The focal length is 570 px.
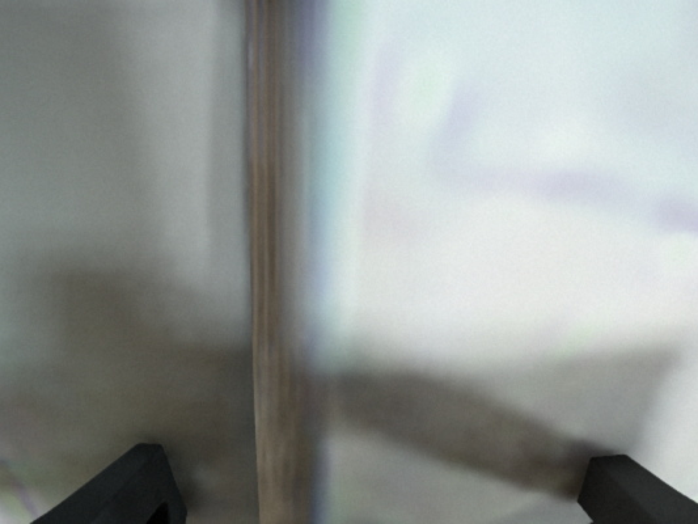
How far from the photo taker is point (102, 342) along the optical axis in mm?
82

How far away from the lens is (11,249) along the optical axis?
73mm

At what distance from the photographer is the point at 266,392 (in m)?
0.08

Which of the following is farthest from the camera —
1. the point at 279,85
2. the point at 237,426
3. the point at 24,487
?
the point at 24,487

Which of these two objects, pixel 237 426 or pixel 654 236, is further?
pixel 237 426

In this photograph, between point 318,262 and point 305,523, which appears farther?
point 305,523

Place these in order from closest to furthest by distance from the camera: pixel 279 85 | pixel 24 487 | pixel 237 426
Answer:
pixel 279 85
pixel 237 426
pixel 24 487

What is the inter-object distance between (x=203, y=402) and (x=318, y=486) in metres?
0.02

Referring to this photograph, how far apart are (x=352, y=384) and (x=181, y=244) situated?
29 mm

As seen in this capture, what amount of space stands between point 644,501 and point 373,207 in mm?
51

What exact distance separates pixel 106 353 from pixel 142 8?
0.05 meters

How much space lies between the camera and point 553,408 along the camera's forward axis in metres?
0.08

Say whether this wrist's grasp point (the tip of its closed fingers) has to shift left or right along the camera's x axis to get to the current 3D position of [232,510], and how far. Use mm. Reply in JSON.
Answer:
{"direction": "left", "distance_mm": 25}

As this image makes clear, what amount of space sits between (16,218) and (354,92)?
4.5 cm

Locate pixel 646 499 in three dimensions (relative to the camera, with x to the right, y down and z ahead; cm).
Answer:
(3.8, 3.0, 7.1)

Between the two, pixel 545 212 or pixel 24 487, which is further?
pixel 24 487

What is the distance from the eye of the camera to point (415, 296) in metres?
0.07

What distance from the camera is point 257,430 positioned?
3.25 inches

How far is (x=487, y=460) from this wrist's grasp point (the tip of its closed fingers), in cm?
3.4

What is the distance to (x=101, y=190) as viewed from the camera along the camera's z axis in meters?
0.07

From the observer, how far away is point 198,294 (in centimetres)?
7.5

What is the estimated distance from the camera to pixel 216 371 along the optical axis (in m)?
0.08

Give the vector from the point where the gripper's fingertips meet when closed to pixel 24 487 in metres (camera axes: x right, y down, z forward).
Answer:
(-0.067, 0.011, 0.005)

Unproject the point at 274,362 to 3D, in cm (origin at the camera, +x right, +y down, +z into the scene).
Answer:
(-1.0, 1.3, 7.5)

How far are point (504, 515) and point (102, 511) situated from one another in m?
0.06

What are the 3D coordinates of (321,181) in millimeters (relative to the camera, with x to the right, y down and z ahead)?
(-3, -9, 60)
